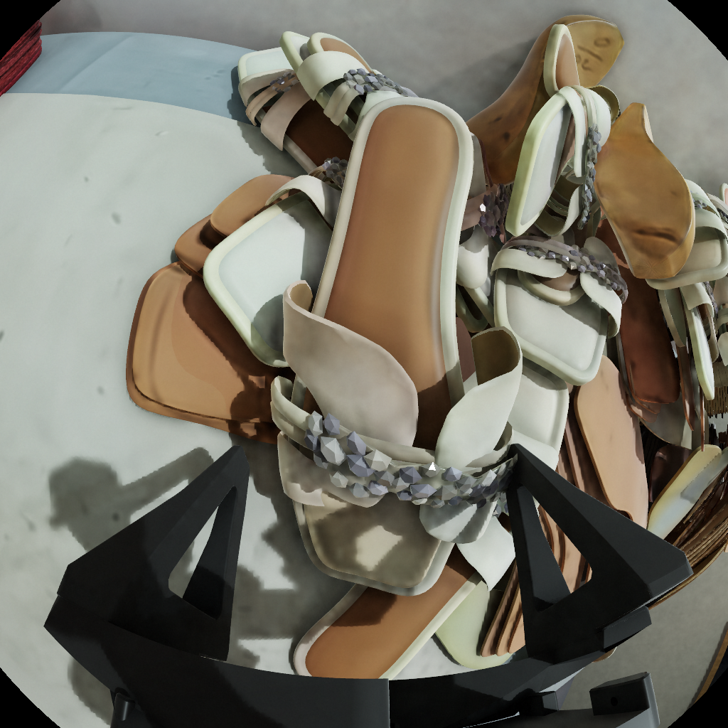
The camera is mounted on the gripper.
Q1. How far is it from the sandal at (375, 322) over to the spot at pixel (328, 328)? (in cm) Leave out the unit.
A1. 3.2

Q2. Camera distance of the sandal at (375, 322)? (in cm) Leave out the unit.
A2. 12.8

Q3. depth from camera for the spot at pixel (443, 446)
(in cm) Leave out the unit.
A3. 9.5

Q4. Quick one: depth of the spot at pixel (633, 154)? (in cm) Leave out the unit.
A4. 14.2

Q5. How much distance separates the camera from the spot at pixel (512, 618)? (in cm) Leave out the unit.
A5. 17.6

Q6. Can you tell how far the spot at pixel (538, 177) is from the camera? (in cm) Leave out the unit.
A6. 12.5

